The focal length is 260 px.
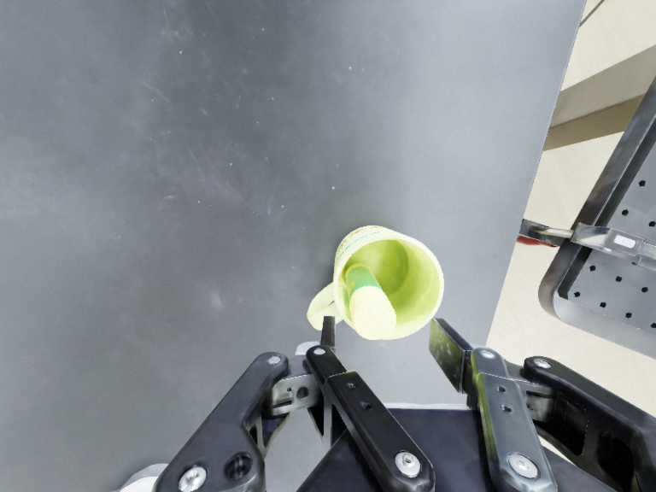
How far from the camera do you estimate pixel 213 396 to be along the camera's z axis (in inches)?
12.95

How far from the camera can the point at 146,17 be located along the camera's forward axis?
0.26 metres

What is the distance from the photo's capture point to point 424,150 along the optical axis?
276mm

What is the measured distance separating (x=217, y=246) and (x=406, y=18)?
1.006 feet

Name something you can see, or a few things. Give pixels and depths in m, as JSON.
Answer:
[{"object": "glue stick", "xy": [364, 276], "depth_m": 0.234}]

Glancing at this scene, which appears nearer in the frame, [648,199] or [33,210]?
[648,199]

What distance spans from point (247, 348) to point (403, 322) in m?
0.20

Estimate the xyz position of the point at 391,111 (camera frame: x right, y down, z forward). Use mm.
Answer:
(66, -140, 271)

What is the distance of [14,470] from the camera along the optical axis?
13.97 inches

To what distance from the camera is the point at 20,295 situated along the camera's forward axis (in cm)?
31.5

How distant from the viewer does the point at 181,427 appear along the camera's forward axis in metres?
0.34

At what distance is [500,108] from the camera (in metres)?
0.27

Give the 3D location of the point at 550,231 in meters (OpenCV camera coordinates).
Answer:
(0.250, -0.017, 0.293)

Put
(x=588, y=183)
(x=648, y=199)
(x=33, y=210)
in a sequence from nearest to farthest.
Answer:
1. (x=648, y=199)
2. (x=33, y=210)
3. (x=588, y=183)

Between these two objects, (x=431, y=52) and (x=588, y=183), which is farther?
(x=588, y=183)

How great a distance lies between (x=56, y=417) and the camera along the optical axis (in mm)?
340

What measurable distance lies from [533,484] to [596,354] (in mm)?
1534

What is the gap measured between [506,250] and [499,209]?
4.7 cm
